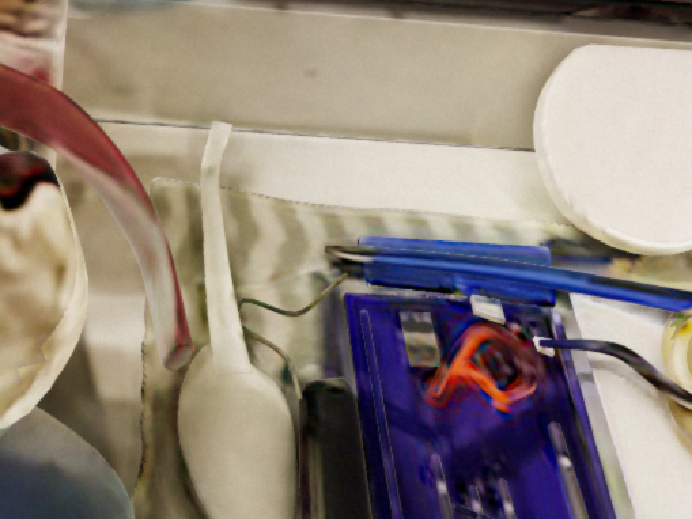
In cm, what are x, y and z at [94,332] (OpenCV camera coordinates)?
(-8.1, 2.4, 29.2)

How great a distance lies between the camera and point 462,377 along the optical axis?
30.0 centimetres

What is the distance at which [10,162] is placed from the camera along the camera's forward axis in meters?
0.18

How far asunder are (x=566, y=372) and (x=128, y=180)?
0.564 ft

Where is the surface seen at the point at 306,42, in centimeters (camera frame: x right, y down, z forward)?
(-1.4, -7.7, 33.0)

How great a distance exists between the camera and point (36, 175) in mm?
181

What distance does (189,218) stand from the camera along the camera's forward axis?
1.049 ft

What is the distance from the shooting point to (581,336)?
32.4cm

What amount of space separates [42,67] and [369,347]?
0.13m

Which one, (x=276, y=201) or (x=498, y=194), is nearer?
(x=276, y=201)

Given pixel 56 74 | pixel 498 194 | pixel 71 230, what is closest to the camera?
pixel 71 230

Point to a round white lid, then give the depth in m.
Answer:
(632,163), 0.335 m

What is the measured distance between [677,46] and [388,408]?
0.565 ft

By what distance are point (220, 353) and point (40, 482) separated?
95 mm

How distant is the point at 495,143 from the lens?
381mm

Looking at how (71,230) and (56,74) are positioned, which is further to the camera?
(56,74)

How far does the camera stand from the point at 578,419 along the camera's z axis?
0.980ft

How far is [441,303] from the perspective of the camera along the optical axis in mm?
316

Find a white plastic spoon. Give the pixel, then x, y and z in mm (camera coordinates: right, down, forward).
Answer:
(223, 393), at (-37, 40, 274)
